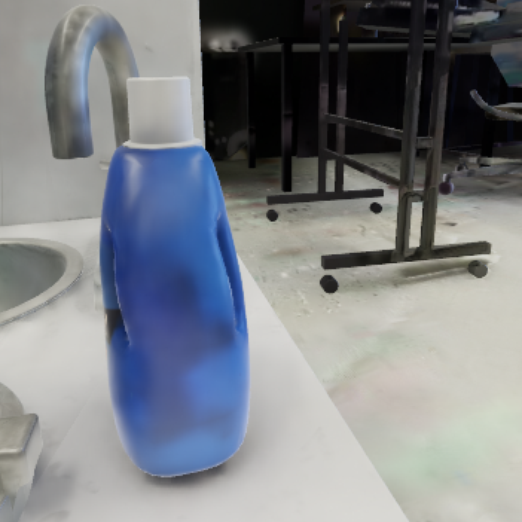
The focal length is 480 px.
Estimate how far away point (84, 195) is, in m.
0.441
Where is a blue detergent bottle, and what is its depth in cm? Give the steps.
Position in the image: (203, 391)
Endpoints: (162, 148), (186, 474)
Size in pixels = sqrt((186 - 162)**2 + (474 - 148)**2) = 327 px
Actual size ~ 10.3 cm
Depth = focal length * actual size / size in pixels = 480 * 10.3 / 327 = 15.1 cm
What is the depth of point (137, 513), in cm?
14.6
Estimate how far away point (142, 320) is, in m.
0.135
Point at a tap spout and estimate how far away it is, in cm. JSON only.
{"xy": [78, 31], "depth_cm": 23.0}
